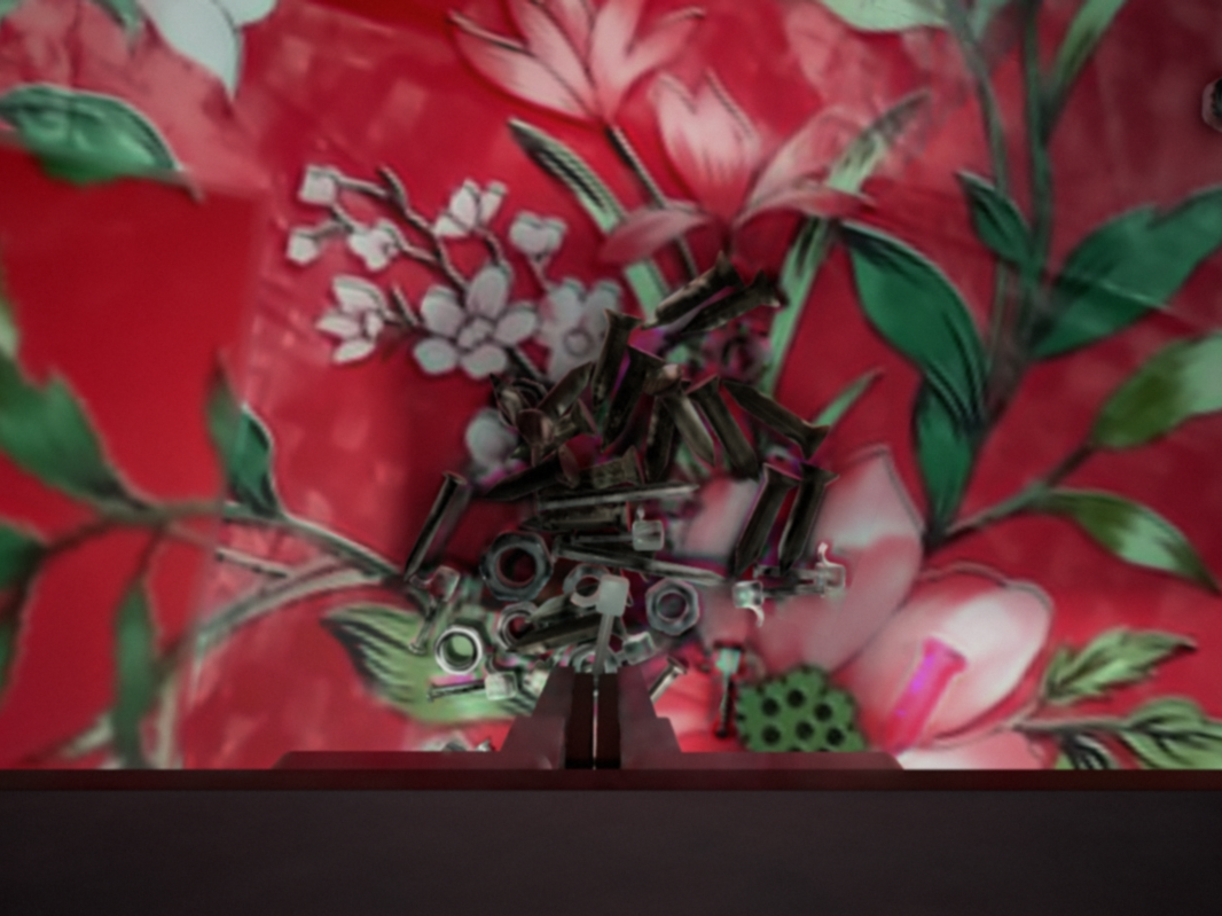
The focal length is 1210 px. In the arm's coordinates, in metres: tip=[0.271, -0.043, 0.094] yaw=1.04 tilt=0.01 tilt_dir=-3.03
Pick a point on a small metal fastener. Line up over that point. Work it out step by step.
Small metal fastener: at (438, 582)
Going straight down, the gripper lands at: (599, 662)
Error right in the picture ~ -0.031 m
Error up in the picture ~ 0.015 m
Picture right, in the arm's axes = (cos(yaw), sin(yaw)) = (cos(1.04), sin(1.04)) = (0.506, 0.862)
Picture up, in the arm's axes = (-sin(yaw), cos(yaw)) = (-0.862, 0.506)
Move = error right * picture right + error up * picture up = -0.031 * (0.506, 0.862) + 0.015 * (-0.862, 0.506) = (-0.029, -0.019) m
Target = tip + move = (0.271, -0.043) + (-0.029, -0.019) = (0.242, -0.062) m
Distance to move = sqrt((-0.029)**2 + (-0.019)**2) = 0.035 m
Lined up before moving (within 0.02 m)? 0.035 >= 0.02, so no
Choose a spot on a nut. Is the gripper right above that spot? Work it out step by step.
Nut: at (491, 563)
Going straight down, the gripper lands at: (599, 662)
Error right in the picture ~ -0.021 m
Error up in the picture ~ 0.019 m
Picture right, in the arm's axes = (cos(yaw), sin(yaw)) = (cos(1.04), sin(1.04)) = (0.506, 0.862)
Picture up, in the arm's axes = (-sin(yaw), cos(yaw)) = (-0.862, 0.506)
Move = error right * picture right + error up * picture up = -0.021 * (0.506, 0.862) + 0.019 * (-0.862, 0.506) = (-0.027, -0.008) m
Target = tip + move = (0.271, -0.043) + (-0.027, -0.008) = (0.244, -0.051) m
Distance to move = sqrt((-0.027)**2 + (-0.008)**2) = 0.028 m
Lined up (within 0.02 m)? 0.028 >= 0.02, so no
